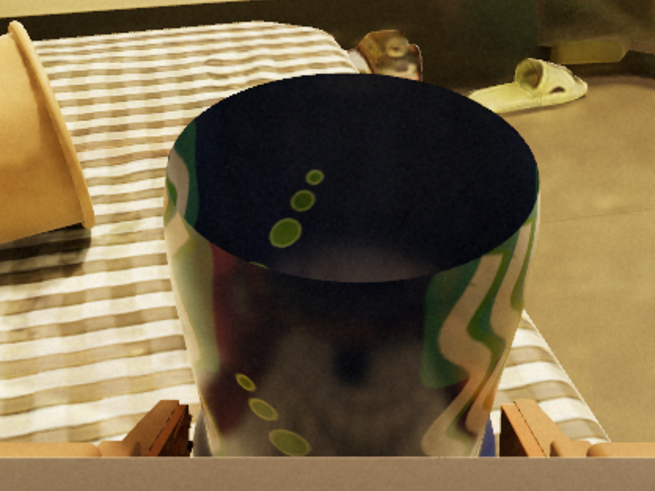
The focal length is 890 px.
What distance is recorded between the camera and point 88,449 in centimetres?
13.0

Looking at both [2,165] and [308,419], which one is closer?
[308,419]

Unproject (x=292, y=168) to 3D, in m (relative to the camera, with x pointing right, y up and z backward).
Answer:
(-0.008, 0.017, -0.197)

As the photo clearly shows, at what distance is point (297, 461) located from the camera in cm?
11.4

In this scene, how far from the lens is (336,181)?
0.201 meters

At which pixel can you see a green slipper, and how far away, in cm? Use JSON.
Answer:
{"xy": [544, 76], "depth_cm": 163.6}

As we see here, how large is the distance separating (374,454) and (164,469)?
0.179ft

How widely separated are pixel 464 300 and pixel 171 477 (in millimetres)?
54

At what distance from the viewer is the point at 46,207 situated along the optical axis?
0.357 meters

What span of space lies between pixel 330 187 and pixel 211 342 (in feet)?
0.202

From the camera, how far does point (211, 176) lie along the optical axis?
0.183 metres

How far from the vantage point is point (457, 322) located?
0.461ft

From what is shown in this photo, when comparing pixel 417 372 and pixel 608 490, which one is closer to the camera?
pixel 608 490

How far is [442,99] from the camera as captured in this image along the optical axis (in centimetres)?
18.0

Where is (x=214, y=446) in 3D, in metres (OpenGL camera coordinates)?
(-0.023, -0.041, -0.184)

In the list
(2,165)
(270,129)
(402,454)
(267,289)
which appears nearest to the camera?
(267,289)

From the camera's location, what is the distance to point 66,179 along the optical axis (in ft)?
1.153

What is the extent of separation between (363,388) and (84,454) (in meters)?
0.044
